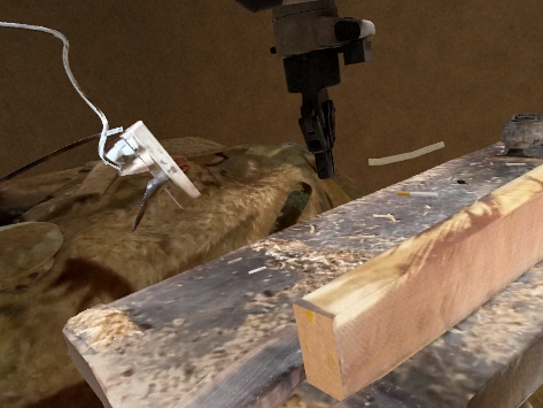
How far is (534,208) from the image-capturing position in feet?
1.46

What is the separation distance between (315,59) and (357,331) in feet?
1.23

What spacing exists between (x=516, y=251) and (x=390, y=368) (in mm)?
196

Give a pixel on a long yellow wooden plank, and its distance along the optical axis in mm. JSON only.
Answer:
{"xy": [427, 287], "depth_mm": 356}

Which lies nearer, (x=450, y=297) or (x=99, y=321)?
(x=450, y=297)

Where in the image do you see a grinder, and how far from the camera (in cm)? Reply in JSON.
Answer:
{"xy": [516, 136], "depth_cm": 79.8}

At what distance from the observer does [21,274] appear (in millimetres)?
880

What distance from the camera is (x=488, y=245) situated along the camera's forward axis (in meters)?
0.40

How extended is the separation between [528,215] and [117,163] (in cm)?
48.8

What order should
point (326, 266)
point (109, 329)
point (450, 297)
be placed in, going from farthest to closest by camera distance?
1. point (326, 266)
2. point (109, 329)
3. point (450, 297)

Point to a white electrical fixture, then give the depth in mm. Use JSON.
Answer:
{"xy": [118, 154], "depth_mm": 591}

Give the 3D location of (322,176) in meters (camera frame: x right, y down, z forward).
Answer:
(0.074, -0.040, 0.638)

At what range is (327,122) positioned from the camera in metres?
0.60

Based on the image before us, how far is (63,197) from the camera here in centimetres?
112.0

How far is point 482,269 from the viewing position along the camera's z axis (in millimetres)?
403

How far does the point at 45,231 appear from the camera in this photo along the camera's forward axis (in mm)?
992

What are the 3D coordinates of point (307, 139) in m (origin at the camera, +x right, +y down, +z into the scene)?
(0.048, -0.086, 0.589)

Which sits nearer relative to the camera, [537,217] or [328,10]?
[537,217]

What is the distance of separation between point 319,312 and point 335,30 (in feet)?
1.24

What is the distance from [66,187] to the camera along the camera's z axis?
3.818ft
